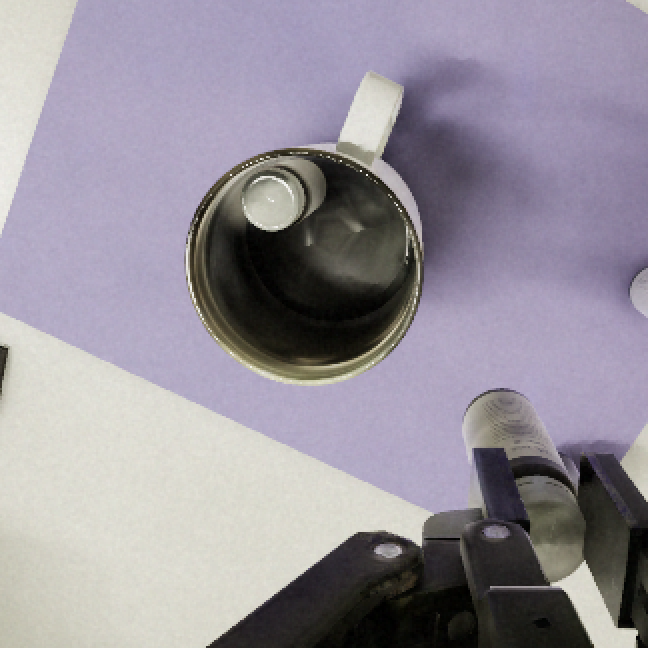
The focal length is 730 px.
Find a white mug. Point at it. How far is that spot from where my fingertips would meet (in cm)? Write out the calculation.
Where the fingertips would meet: pixel (538, 489), depth: about 16.9 cm
White mug: pixel (293, 315), depth: about 34.5 cm
Forward = object depth - fingertip depth = 34.5 - 16.9 = 17.6 cm
Right of the fingertips: about -8.7 cm
Down from the fingertips: about -5.9 cm
Straight-line distance = sqrt(forward^2 + right^2 + down^2) = sqrt(17.6^2 + (-8.7)^2 + (-5.9)^2) = 20.5 cm
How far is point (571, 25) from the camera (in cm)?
32.0
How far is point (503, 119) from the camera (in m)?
0.333
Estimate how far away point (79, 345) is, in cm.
37.0
